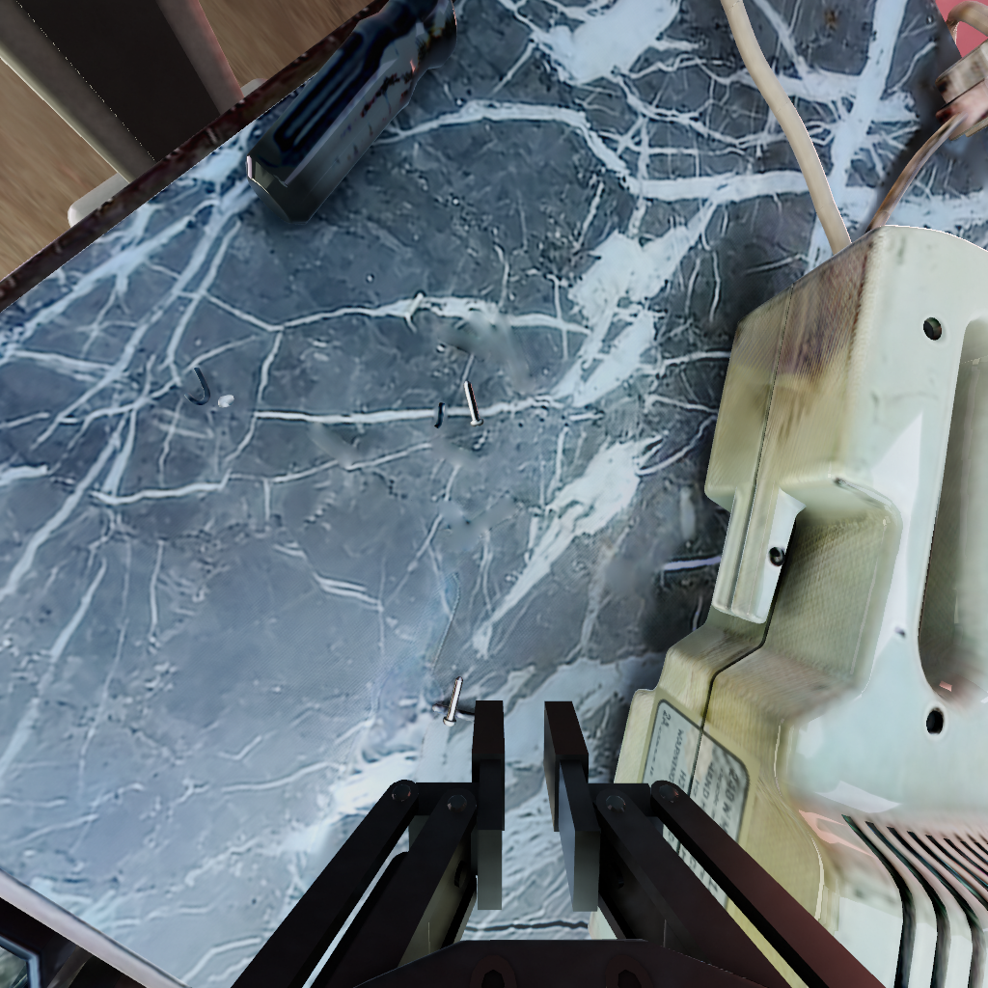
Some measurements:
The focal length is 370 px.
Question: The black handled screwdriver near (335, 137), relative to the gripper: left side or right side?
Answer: left

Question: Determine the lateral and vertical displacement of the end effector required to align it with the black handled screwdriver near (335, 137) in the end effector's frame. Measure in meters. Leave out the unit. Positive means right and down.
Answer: -0.053, -0.160

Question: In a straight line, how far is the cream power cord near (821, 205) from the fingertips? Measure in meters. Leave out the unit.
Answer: 0.203

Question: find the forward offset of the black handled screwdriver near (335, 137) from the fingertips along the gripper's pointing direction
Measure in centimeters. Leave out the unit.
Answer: 2.6

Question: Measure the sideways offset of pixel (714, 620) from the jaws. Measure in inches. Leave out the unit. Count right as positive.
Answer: +2.9

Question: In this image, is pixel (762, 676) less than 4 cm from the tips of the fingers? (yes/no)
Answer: No

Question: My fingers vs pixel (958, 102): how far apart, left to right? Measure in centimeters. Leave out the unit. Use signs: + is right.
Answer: +18.5

